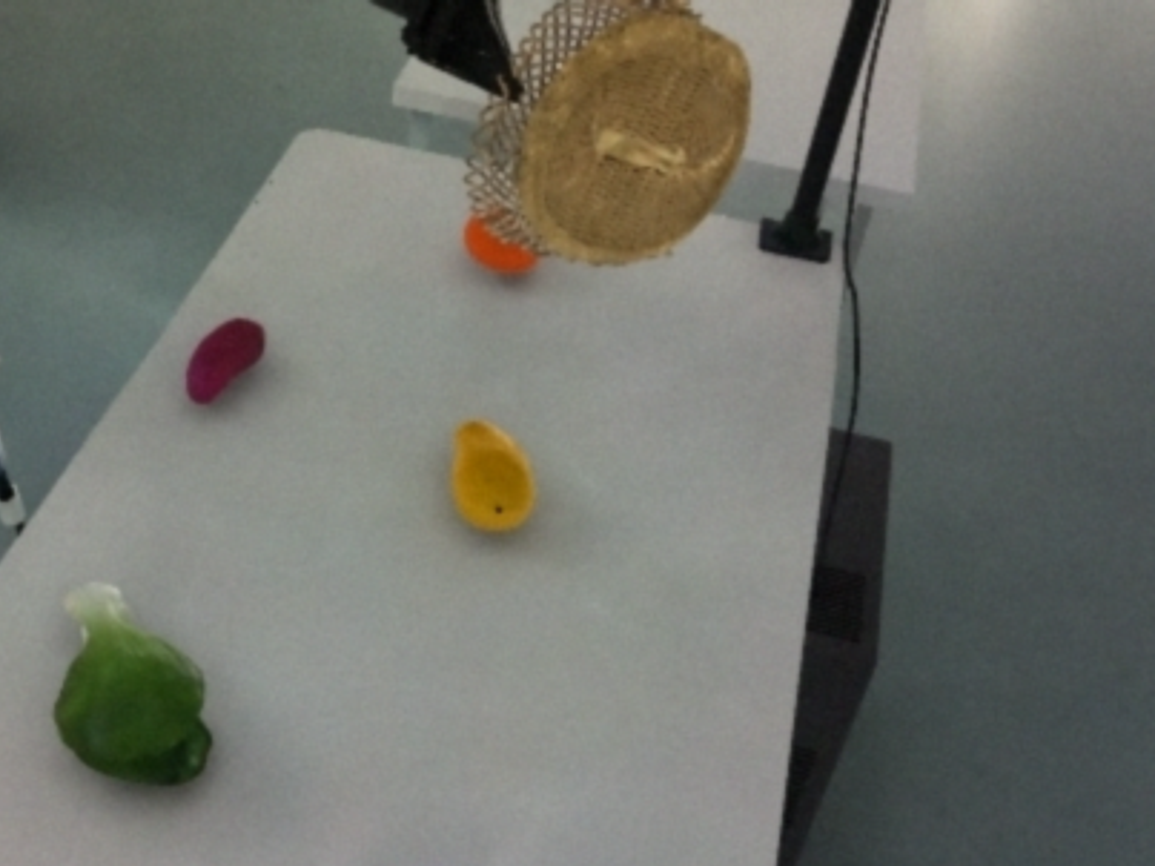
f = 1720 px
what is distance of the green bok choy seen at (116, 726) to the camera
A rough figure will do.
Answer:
The depth is 1.1 m.
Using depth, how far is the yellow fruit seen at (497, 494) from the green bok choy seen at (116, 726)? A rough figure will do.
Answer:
Close to 0.4 m.
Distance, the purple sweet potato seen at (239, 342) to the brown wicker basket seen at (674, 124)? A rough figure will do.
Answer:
approx 0.4 m
